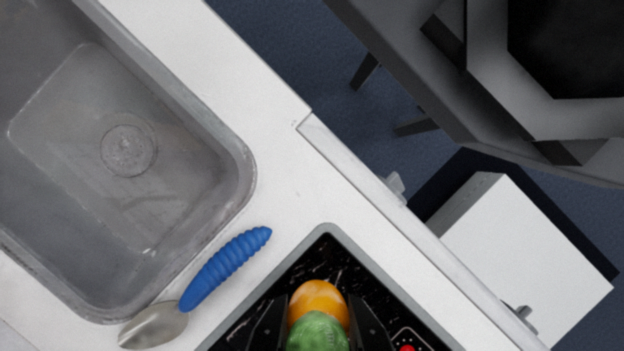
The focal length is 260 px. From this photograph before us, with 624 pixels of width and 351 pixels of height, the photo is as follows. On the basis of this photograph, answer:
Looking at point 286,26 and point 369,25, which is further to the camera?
point 286,26

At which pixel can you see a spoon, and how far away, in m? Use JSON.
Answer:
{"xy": [225, 261], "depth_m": 0.191}

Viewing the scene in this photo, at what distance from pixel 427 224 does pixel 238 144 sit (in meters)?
0.955

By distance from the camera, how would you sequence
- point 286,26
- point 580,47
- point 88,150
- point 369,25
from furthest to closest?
point 286,26 → point 88,150 → point 369,25 → point 580,47

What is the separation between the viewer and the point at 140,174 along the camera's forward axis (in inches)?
10.05

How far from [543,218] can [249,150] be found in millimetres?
1072

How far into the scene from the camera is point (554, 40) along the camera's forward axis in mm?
137

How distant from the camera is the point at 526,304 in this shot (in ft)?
2.946

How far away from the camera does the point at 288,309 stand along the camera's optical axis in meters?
0.158

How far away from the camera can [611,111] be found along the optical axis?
0.545 feet

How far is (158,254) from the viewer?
24.1 centimetres

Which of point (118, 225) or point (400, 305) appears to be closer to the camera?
point (400, 305)

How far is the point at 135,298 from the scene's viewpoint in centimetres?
20.8

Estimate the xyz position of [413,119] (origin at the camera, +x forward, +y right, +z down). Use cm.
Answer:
(84.6, 32.3, -17.8)

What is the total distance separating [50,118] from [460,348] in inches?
16.49

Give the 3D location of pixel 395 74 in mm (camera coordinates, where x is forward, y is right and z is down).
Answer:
(207, 65, -79)

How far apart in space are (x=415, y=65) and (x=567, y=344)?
1510 millimetres

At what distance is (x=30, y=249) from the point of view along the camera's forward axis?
205 millimetres
